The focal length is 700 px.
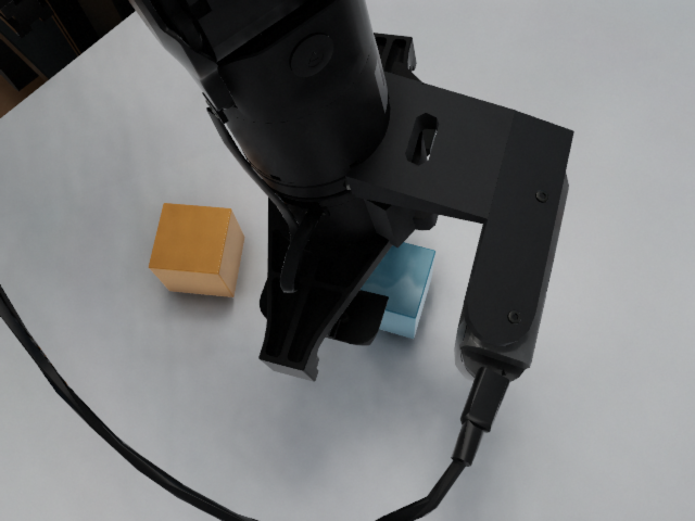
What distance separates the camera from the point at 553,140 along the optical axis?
254mm

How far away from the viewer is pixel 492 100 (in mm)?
458

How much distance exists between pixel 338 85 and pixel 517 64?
0.972 feet

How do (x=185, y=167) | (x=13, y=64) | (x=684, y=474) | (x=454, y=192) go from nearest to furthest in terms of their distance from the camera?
(x=454, y=192)
(x=684, y=474)
(x=185, y=167)
(x=13, y=64)

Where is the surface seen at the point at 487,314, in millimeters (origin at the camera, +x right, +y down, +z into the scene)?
(46, 18, 231)

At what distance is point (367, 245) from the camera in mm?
289

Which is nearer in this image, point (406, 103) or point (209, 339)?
point (406, 103)

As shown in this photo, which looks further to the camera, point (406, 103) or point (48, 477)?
point (48, 477)

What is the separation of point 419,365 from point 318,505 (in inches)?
3.67

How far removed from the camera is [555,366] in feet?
1.282

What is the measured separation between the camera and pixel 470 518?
364 millimetres

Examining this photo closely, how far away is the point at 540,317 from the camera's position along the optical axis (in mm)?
241

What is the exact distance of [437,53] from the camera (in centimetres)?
47.5

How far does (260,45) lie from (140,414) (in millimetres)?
271

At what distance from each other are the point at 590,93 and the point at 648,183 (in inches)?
2.83

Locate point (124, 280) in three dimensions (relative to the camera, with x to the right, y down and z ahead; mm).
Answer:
(-136, 12, 426)

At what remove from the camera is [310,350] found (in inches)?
10.89

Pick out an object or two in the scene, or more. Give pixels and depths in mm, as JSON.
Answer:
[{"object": "orange block", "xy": [194, 259], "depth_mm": 385}]
